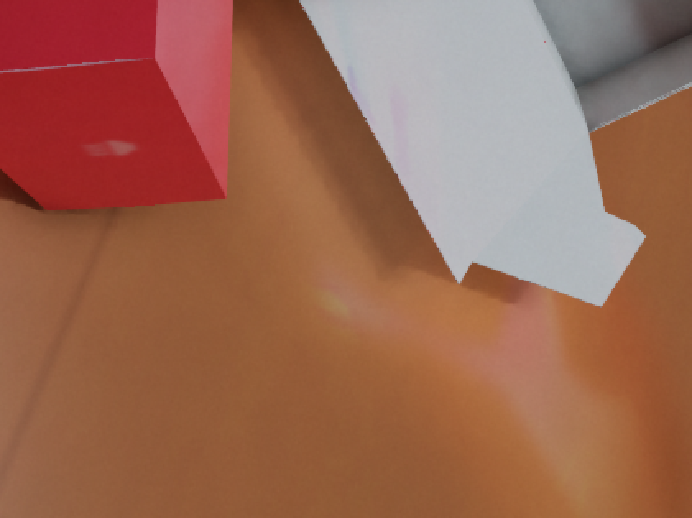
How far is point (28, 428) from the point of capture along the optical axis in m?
0.343

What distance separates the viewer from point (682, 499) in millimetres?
605

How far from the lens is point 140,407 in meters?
0.374

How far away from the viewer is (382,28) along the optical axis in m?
0.434

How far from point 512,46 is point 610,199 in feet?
0.460

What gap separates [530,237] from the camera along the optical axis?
47.9 cm

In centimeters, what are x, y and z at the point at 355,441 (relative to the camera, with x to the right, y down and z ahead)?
(0.3, 7.3, 44.3)

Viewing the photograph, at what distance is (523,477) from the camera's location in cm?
51.4

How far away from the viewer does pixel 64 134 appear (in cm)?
29.0

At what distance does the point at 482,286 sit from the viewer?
513mm

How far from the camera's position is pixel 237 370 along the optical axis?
1.333 ft

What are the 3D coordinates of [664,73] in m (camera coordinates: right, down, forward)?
(0.146, -0.085, 0.532)

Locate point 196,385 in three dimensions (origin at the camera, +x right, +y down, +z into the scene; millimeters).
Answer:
(-54, 45, 392)
